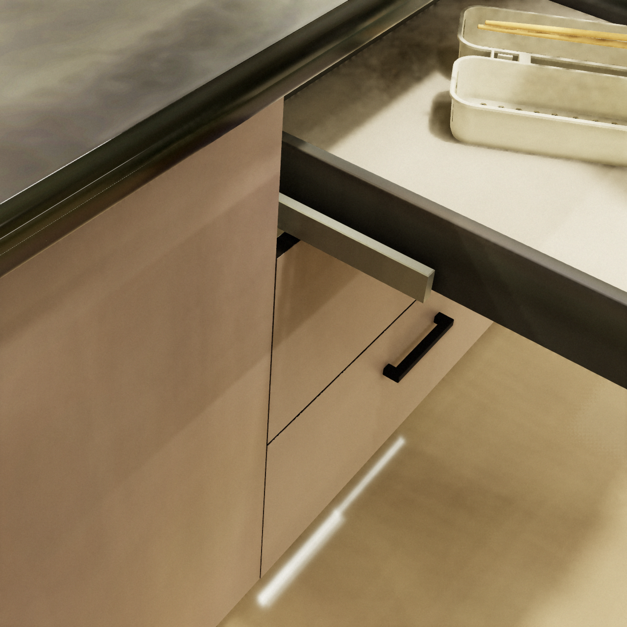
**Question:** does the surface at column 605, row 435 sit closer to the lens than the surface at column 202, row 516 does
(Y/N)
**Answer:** N

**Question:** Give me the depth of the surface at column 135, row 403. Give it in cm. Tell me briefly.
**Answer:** 80.3 centimetres.

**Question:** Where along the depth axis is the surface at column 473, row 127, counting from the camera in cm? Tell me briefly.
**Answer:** It's 95.1 centimetres away.

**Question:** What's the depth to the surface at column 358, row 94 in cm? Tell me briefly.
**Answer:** Roughly 102.3 centimetres from the viewpoint.

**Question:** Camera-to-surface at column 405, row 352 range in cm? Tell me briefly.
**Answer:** 131.1 centimetres or so.

